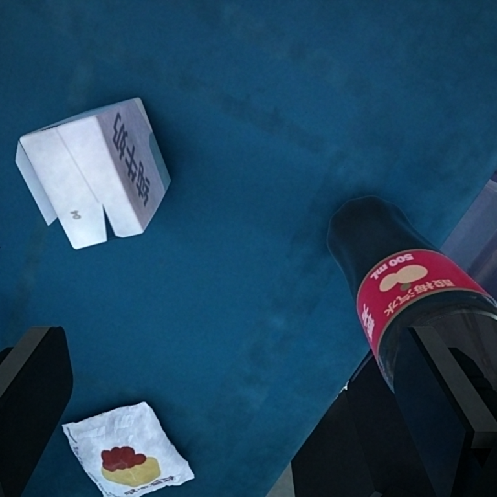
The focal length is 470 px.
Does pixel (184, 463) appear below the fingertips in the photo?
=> yes
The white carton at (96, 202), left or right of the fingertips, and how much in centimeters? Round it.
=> left by 7 cm
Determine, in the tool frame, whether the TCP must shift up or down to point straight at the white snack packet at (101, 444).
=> down
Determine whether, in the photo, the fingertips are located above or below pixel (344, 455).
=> above
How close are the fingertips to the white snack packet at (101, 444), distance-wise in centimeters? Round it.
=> 34 cm
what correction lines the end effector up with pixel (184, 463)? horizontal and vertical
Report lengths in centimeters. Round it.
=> left by 6 cm and down by 28 cm
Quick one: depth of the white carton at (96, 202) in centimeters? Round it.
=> 24 cm
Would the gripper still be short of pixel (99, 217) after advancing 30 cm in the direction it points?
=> no
